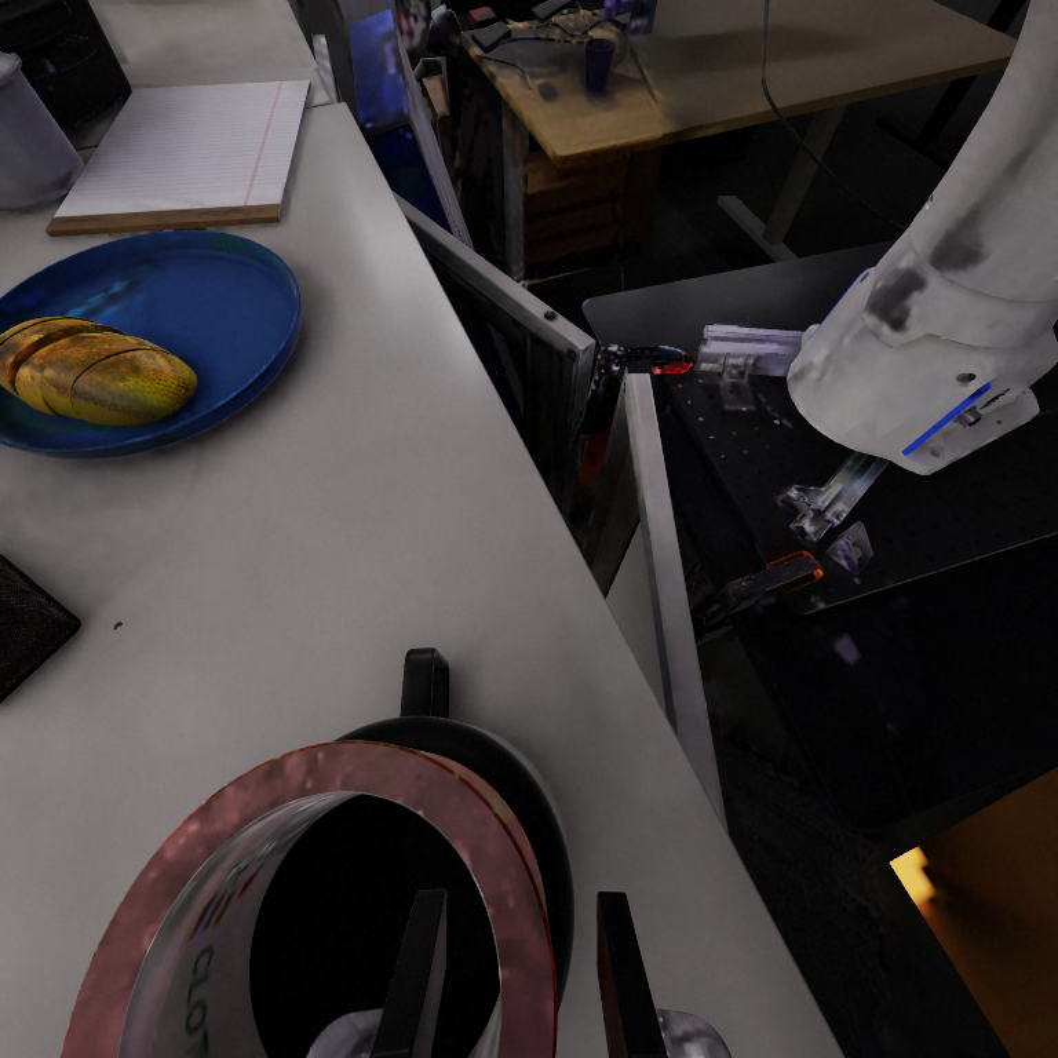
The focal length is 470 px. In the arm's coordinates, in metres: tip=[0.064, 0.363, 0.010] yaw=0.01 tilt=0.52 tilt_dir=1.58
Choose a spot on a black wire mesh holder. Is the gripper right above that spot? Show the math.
Black wire mesh holder: pixel (44, 594)
Where the gripper would land: (522, 896)
Offset right in the picture ≈ -0.286 m
Offset up in the picture ≈ 0.127 m
Picture right, in the arm's axes = (cos(yaw), sin(yaw)) = (cos(0.01), sin(0.01)) = (1.000, 0.010)
Picture up, in the arm's axes = (-sin(yaw), cos(yaw)) = (-0.010, 1.000)
Move = offset right * picture right + offset up * picture up = -0.286 * (1.000, 0.010) + 0.127 * (-0.010, 1.000) = (-0.287, 0.124) m
New position = tip + move = (0.064, 0.363) + (-0.287, 0.124) = (-0.223, 0.487) m
Distance to move = sqrt((-0.287)^2 + 0.124^2) = 0.313 m
Lined up (within 0.02 m)? 0.313 >= 0.02, so no
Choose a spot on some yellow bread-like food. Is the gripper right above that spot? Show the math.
Yellow bread-like food: pixel (65, 375)
Where the gripper would land: (522, 896)
Offset right in the picture ≈ -0.311 m
Offset up in the picture ≈ 0.271 m
Picture right, in the arm's axes = (cos(yaw), sin(yaw)) = (cos(0.01), sin(0.01)) = (1.000, 0.010)
Picture up, in the arm's axes = (-sin(yaw), cos(yaw)) = (-0.010, 1.000)
Move = offset right * picture right + offset up * picture up = -0.311 * (1.000, 0.010) + 0.271 * (-0.010, 1.000) = (-0.314, 0.268) m
New position = tip + move = (0.064, 0.363) + (-0.314, 0.268) = (-0.250, 0.631) m
Distance to move = sqrt((-0.314)^2 + 0.268^2) = 0.413 m
Lined up (within 0.02 m)? 0.413 >= 0.02, so no
